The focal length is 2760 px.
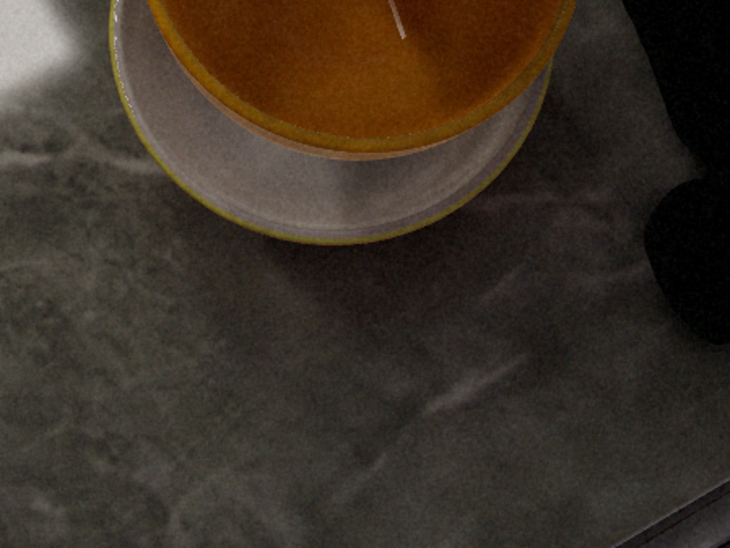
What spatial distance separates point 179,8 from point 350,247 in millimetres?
103

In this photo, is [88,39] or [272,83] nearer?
[272,83]

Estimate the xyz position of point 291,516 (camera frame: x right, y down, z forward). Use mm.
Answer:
(-20, 66, 754)

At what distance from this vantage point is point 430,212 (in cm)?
71.5

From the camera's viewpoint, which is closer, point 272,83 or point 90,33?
point 272,83

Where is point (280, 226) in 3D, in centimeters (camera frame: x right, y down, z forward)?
(-2.2, -1.2, 71.3)

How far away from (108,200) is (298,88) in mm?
83

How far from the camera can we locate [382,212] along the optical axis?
0.74 meters

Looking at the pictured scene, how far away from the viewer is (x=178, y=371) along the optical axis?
0.76 metres

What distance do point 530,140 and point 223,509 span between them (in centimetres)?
13.6

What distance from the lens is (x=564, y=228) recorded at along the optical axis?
0.78m

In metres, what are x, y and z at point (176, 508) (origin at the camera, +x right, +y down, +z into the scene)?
(-0.051, 0.064, 0.754)

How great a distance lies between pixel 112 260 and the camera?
30.25 inches

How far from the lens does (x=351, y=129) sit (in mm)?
705

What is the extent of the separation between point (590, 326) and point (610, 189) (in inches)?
1.56

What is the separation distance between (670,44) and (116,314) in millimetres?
174

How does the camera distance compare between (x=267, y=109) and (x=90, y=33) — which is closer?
(x=267, y=109)

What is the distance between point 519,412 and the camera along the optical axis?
763 mm

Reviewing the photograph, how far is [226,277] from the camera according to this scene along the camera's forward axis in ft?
2.52

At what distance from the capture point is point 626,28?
0.79m

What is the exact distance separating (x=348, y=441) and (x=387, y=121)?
10.0 cm
